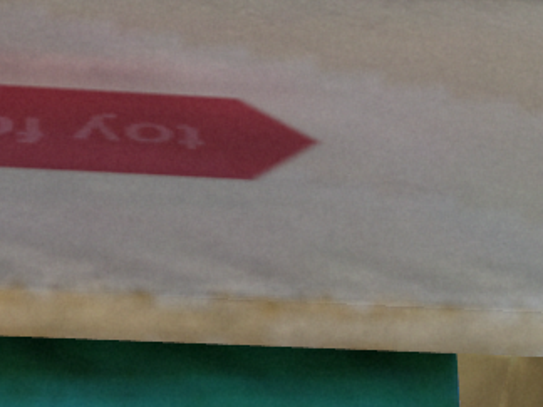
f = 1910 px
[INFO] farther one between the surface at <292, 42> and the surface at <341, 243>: The surface at <292, 42>.
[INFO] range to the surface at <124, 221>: 164 millimeters.
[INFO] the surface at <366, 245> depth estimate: 166 millimeters.
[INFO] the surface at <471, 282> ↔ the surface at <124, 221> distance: 30 millimeters.
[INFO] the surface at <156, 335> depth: 158 millimeters.
